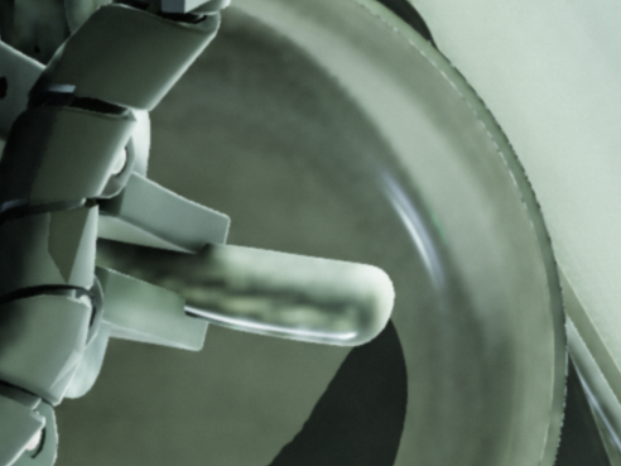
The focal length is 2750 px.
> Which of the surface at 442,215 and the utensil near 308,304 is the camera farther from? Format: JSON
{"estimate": "surface at 442,215"}
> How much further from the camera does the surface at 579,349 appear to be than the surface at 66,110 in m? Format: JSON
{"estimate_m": 0.308}
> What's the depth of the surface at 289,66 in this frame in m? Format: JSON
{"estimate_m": 0.587}
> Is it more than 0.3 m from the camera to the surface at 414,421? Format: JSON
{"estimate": true}
